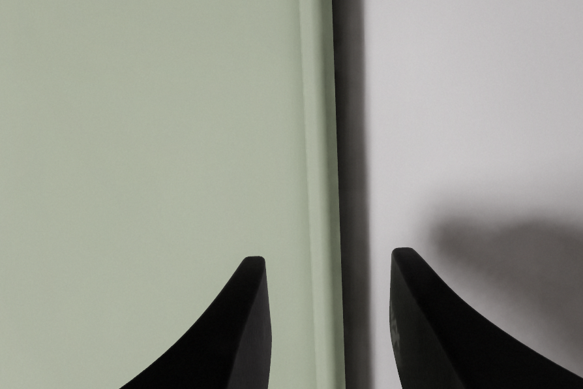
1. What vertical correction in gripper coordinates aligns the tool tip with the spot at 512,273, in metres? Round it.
down by 0.01 m
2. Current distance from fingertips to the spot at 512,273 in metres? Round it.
0.06 m
